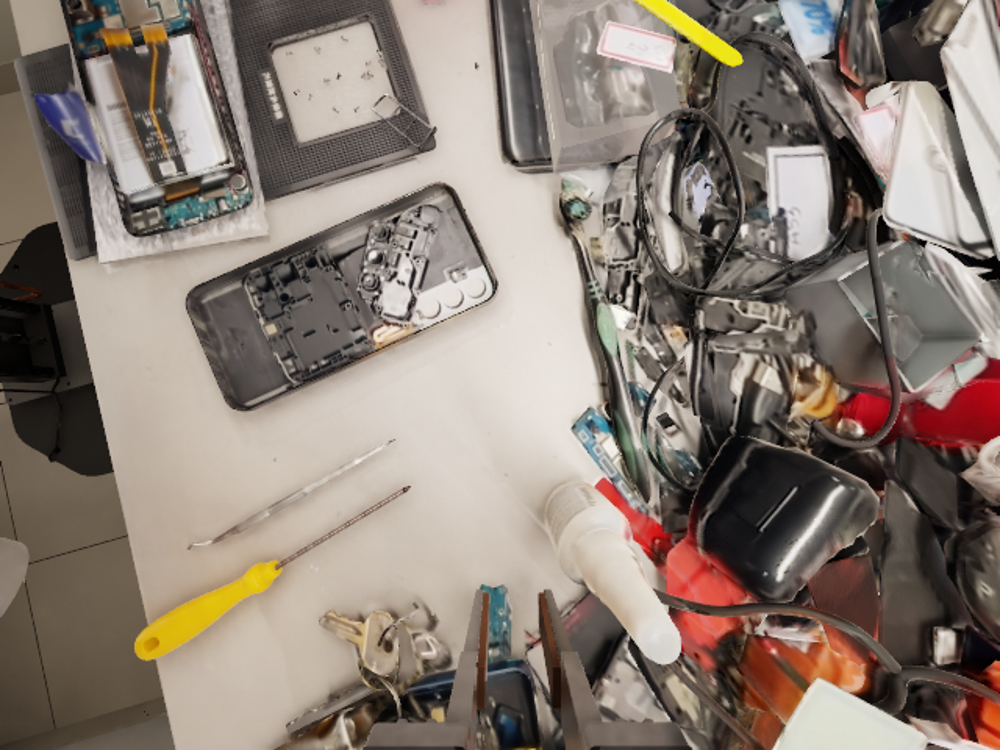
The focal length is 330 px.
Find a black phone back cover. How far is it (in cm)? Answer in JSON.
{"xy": [455, 264], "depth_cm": 20.3}
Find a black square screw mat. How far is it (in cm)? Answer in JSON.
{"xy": [378, 139], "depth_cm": 20.5}
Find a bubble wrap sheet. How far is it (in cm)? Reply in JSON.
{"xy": [113, 233], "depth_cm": 19.8}
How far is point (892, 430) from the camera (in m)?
0.190
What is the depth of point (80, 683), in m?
0.938
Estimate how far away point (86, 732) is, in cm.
88.1
